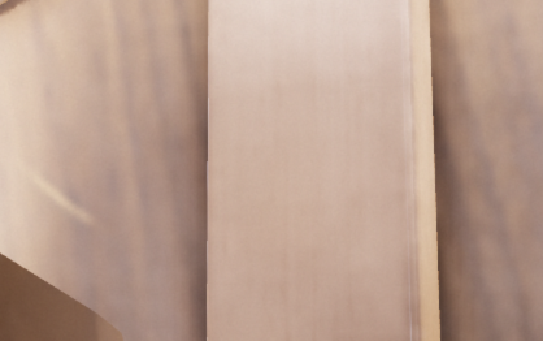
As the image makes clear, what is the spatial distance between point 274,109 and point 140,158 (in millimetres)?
29

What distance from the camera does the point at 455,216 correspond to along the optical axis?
0.135 m

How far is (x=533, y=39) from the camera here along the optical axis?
138mm

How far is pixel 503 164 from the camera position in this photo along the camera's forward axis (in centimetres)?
13.5

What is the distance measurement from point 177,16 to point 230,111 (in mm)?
28

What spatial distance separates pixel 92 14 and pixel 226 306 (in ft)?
0.181

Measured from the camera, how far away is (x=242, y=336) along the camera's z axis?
0.124 metres

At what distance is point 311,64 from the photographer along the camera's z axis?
0.129 meters

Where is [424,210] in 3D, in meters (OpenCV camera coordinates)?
(0.018, 0.005, 0.124)

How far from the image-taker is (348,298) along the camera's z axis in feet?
0.395

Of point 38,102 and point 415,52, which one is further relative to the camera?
point 38,102

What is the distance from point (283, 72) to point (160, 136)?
27mm

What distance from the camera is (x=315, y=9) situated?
13.0cm

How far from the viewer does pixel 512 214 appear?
133 millimetres

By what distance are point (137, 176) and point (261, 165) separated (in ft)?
0.091

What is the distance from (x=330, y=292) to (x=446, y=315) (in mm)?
20

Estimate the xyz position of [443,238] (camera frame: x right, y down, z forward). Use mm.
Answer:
(22, 9, 135)

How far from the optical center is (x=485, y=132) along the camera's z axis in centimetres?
13.7

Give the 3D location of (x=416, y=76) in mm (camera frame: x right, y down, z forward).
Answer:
(17, -11, 126)

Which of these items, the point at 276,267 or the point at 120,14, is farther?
the point at 120,14
